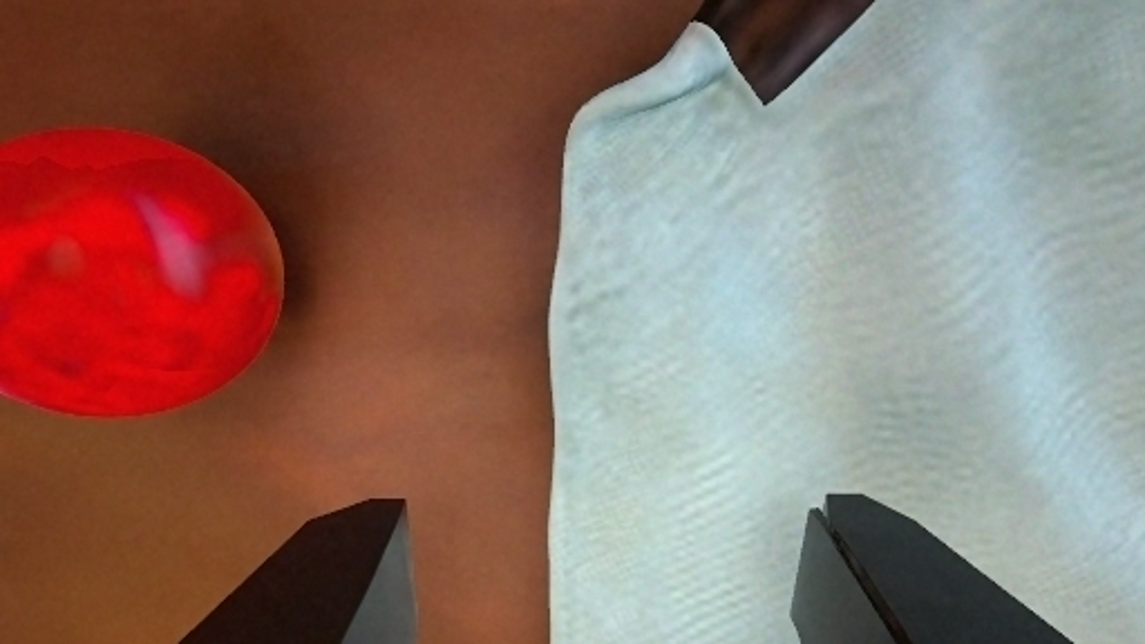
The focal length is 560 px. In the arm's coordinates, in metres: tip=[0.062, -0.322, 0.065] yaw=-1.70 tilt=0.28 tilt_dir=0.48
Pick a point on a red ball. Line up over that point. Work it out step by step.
Red ball: at (159, 271)
Spot straight below the gripper: (618, 464)
Offset right in the image ≈ -0.059 m
Offset up in the image ≈ 0.037 m
Image right, in the arm's axes = (cos(yaw), sin(yaw)) = (cos(-1.70), sin(-1.70)) = (-0.129, -0.992)
Image up, in the arm's axes = (-sin(yaw), cos(yaw)) = (0.992, -0.129)
Move = offset right · image right + offset up · image up = -0.059 · (-0.129, -0.992) + 0.037 · (0.992, -0.129) = (0.044, 0.054) m
Goal = tip + move = (0.062, -0.322) + (0.044, 0.054) = (0.106, -0.268) m
Length of the move = √(0.044² + 0.054²) = 0.070 m
Lined up before moving (within 0.02 m)? 0.070 ≥ 0.02, so no
